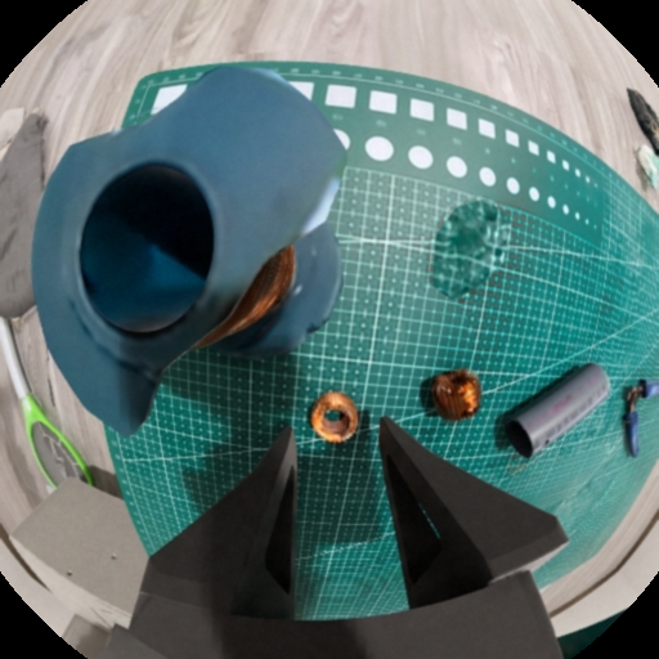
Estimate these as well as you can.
Seen from the camera, of the fly swatter racket located at [63, 449] and the copper wire spool located at [241, 161] the further one is the fly swatter racket.
Seen from the camera, the copper coil located at [349, 426] lies at a depth of 4.3 inches.
The depth of the spot at pixel [315, 407] is 4.3 inches.
The spot at pixel [182, 236] lies at a distance from the copper coil located at [349, 426] of about 3.7 inches.
From the viewpoint of this photo, the grey tube located at [572, 397] is 4.1 inches away.
The range from the camera to the spot at pixel [345, 584] is 5.9 inches.
